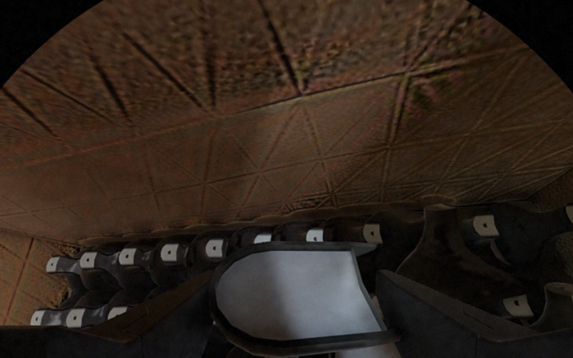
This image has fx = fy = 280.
The distance between the lens and pixel <236, 12> is 7 centimetres.
The estimated depth of pixel <228, 213> from the camera is 23 centimetres.
Seen from the camera, of pixel <83, 38> and pixel <53, 283> the further one is pixel <53, 283>.
The distance between the lens and pixel <235, 314> is 9 centimetres.
Pixel <102, 107> has a depth from the camera of 10 centimetres.
The depth of pixel <2, 124> is 10 centimetres.
